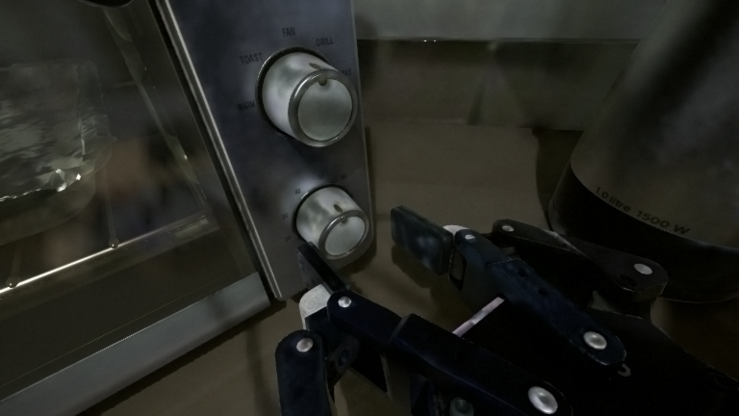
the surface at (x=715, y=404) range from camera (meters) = 0.070
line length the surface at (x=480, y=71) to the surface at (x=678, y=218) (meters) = 0.276
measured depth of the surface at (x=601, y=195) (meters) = 0.210
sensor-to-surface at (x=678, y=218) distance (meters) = 0.179
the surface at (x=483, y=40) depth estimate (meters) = 0.366
